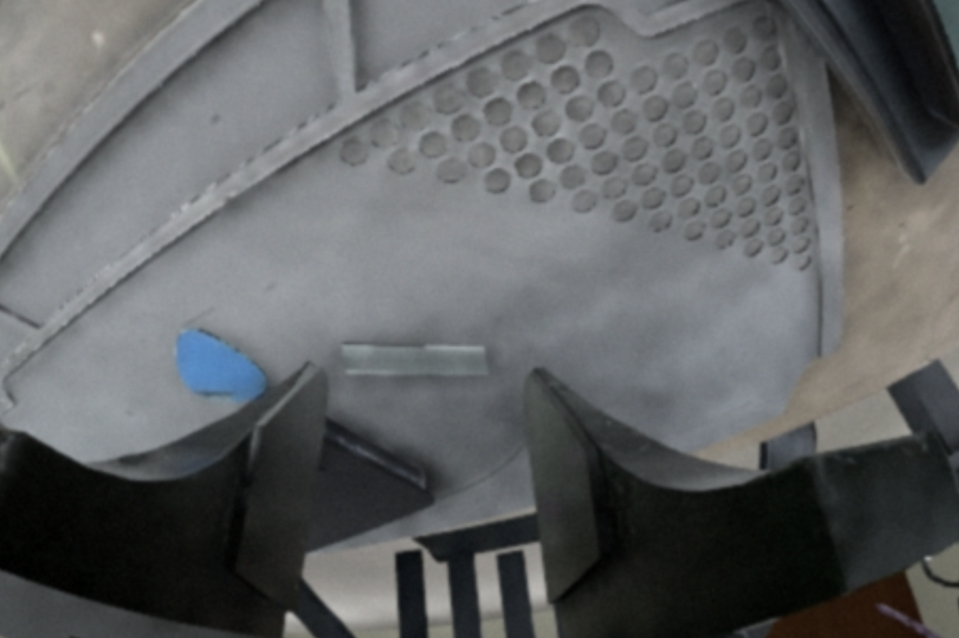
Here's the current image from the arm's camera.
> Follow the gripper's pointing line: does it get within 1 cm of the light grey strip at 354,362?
No
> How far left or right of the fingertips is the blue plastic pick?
7.0 cm to the left, more or less.
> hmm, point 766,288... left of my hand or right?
Right, that's it.
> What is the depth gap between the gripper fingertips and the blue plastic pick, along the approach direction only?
0.7 cm forward.
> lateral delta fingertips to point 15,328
14.9 cm to the left, more or less.
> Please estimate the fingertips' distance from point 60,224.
Something like 11.2 cm.
